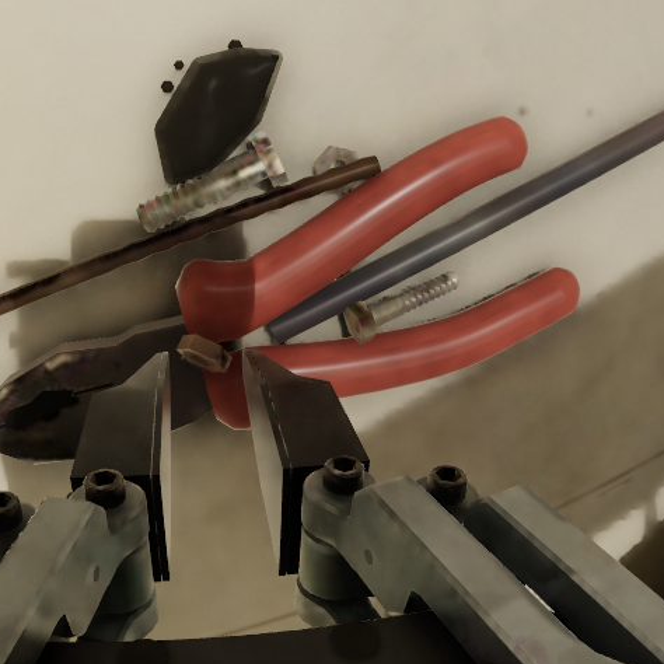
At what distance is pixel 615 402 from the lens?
0.681 ft

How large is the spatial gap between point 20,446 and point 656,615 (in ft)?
0.511

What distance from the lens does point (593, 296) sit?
0.189m

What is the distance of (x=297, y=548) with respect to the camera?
0.089 m

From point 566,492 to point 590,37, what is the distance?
15.3 cm

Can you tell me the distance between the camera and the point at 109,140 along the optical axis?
14.0cm

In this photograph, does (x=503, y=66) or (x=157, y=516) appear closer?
(x=157, y=516)

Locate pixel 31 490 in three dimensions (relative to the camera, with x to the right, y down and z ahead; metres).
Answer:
(-0.090, 0.050, 0.169)

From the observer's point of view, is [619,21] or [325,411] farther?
[619,21]

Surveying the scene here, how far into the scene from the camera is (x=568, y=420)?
0.205 metres

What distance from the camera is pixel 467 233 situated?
0.162 meters

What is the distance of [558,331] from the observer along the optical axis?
190mm

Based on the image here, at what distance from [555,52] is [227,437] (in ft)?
0.482

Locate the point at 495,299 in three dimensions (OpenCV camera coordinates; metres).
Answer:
(0.047, -0.009, 0.172)

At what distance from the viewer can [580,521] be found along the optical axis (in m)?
0.226

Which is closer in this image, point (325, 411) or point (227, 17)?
point (325, 411)
